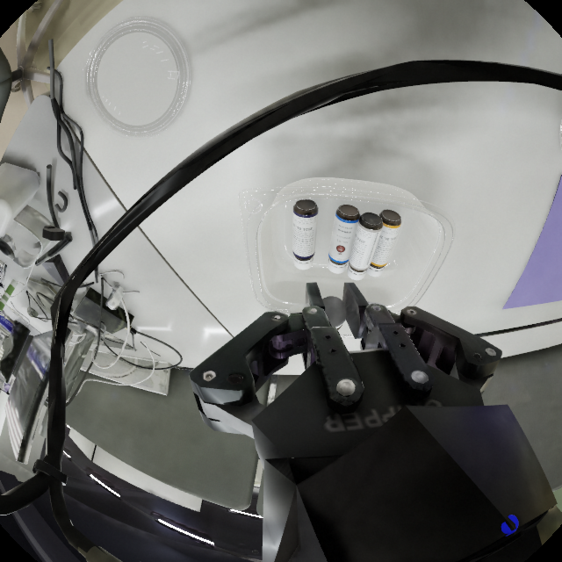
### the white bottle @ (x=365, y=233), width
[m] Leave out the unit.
0.02

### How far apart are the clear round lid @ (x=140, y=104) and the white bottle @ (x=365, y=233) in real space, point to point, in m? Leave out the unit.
0.25

